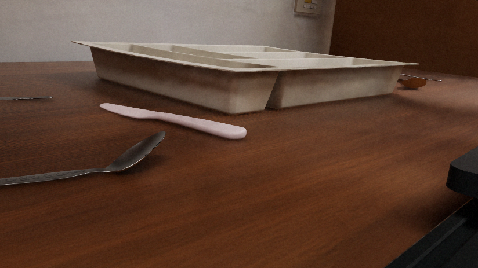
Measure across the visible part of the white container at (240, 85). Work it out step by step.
Physical span: about 45.6 cm
Edges: (98, 76), (396, 83)
Span in pixels = sqrt((396 - 98)^2 + (83 - 76)^2) = 298 px
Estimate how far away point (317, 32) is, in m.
1.396
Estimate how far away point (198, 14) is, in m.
1.026
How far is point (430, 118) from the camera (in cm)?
53.1
